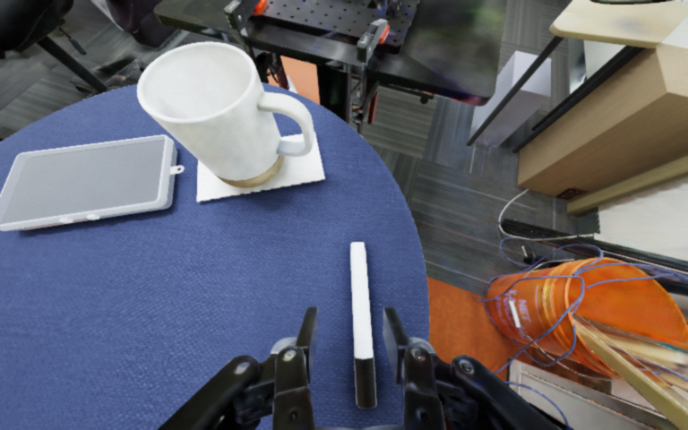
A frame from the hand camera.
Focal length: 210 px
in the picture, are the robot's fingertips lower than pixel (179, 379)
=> no
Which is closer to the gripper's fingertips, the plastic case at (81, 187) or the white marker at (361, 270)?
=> the white marker
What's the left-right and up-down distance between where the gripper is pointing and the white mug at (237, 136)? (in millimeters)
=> 91 mm to the left, 128 mm up
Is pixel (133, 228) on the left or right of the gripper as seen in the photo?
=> left
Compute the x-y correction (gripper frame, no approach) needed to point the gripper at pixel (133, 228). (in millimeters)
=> 247 mm to the left, 40 mm up
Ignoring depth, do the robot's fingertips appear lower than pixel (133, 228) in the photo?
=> yes
